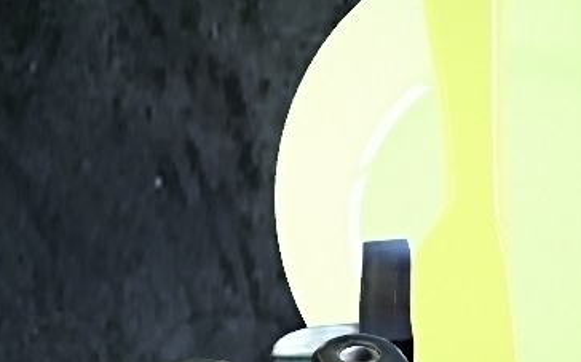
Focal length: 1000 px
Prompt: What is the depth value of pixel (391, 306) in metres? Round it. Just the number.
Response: 0.14

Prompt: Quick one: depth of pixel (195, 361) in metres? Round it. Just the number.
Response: 0.12

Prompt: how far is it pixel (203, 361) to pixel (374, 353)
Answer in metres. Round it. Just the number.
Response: 0.02

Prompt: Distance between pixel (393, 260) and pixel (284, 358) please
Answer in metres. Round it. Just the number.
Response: 0.03

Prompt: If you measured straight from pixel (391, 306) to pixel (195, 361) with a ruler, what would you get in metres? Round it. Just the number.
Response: 0.03

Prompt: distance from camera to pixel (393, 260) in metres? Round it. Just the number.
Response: 0.15

